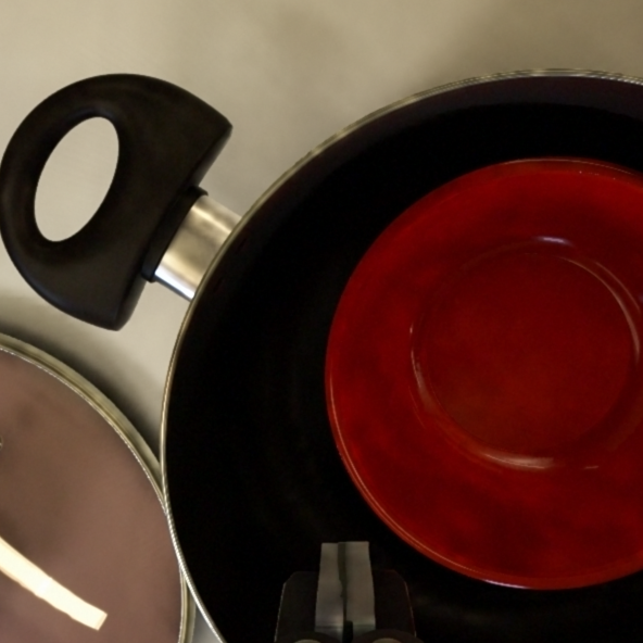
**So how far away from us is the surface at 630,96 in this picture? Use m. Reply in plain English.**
Looking through the camera, the surface at 630,96 is about 0.261 m away.

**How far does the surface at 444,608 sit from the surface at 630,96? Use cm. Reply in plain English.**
The surface at 630,96 and the surface at 444,608 are 23.5 cm apart.

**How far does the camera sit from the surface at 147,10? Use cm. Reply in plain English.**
In this image, the depth of the surface at 147,10 is roughly 35.9 cm.

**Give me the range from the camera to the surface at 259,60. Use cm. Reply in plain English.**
The z-distance from the camera to the surface at 259,60 is 35.7 cm.

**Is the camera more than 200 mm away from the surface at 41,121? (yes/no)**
Yes.

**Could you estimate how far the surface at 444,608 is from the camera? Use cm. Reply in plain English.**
In camera coordinates, the surface at 444,608 has a depth of 37.6 cm.

